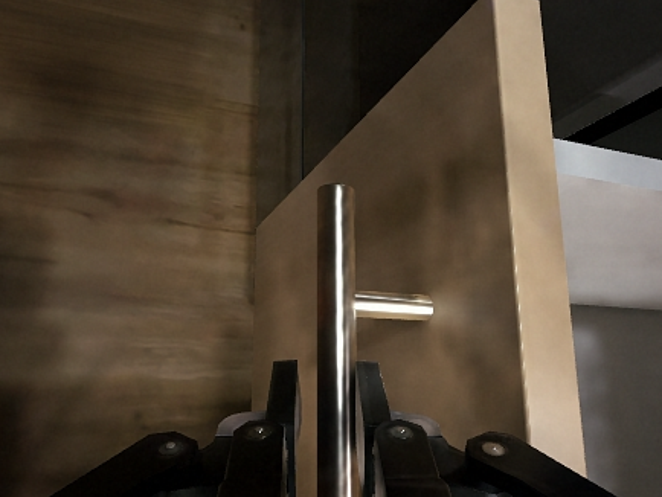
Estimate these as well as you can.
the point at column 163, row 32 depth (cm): 87
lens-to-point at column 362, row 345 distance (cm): 22
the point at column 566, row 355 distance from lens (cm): 14
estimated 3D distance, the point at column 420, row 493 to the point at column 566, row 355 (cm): 7
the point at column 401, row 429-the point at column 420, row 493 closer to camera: point at column 420, row 493
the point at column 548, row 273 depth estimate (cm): 15
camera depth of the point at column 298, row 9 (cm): 68
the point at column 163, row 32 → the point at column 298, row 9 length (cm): 30
